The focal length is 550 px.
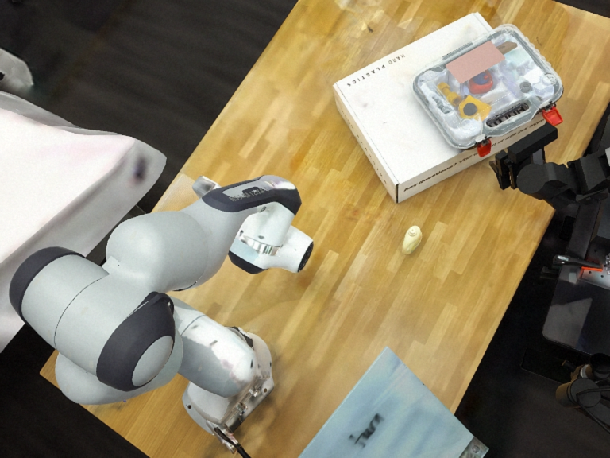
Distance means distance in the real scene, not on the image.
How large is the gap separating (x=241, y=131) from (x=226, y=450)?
0.82 meters

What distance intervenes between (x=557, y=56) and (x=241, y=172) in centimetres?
88.7

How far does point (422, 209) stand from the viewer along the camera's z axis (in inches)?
53.15

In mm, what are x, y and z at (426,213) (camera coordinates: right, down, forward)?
(298, -38, 1345)

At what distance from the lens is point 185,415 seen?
127.0 centimetres

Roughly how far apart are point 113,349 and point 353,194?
886 mm

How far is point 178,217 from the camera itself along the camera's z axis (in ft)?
2.41

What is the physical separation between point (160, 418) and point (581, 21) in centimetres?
147.6

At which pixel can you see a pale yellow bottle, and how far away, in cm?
[408, 244], 125.7 cm

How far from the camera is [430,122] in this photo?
1305mm

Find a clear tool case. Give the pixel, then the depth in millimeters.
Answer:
(482, 71), 1237 millimeters

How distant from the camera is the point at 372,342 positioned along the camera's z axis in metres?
1.26

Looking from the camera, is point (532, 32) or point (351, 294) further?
point (532, 32)

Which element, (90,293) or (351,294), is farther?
(351,294)

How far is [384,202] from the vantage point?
54.05 inches

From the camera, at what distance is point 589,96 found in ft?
4.53

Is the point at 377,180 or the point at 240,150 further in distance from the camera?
the point at 240,150

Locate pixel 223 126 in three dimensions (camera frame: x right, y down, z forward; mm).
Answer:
(-228, -288, 1529)

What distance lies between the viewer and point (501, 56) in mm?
1244
